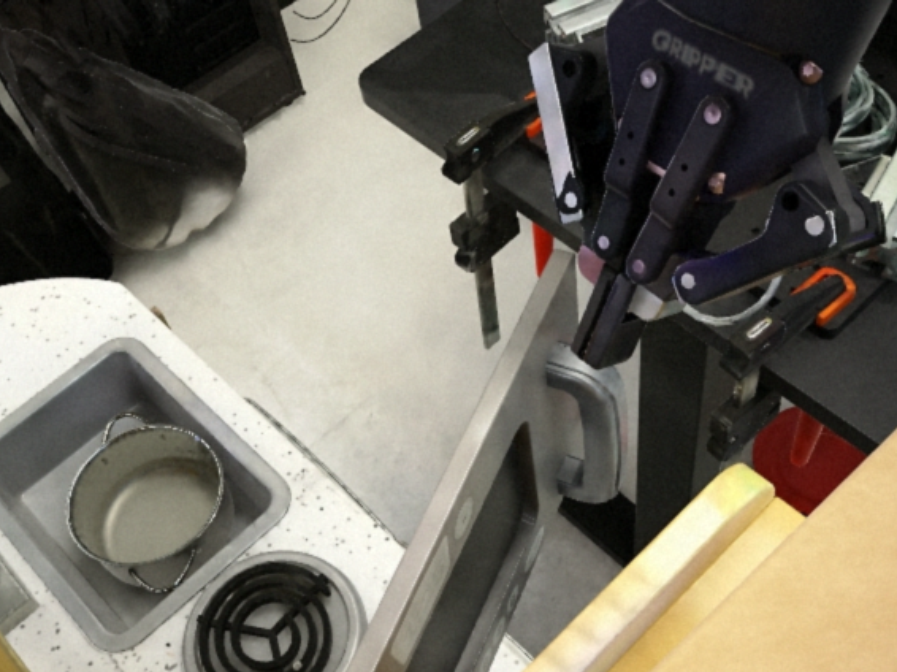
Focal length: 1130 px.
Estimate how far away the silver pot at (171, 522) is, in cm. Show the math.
True size ≈ 12.9 cm
Edges: (110, 571), (198, 434)
Apparent size = sqrt((198 - 110)^2 + (571 - 434)^2) = 163 px
Distance from the camera = focal length * true size / apparent size = 1130 * 12.9 / 163 = 89.4 cm
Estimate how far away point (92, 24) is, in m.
1.666
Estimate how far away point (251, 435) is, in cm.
91.7
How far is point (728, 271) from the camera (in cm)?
34.6
